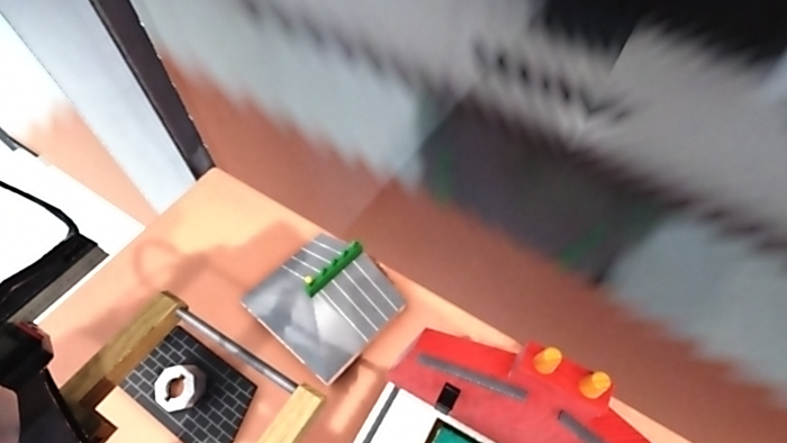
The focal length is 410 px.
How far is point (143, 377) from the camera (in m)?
0.37
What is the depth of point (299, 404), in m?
0.20
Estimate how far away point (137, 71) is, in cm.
42.4
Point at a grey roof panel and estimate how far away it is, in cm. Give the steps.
Pixel: (318, 313)
Edges: (283, 343), (368, 258)
Span in the image = sqrt((368 - 283)^2 + (343 - 258)^2) = 120 px
True span ≈ 11.2 cm
Depth = focal length * true span / span in the image = 410 * 11.2 / 120 = 38.3 cm
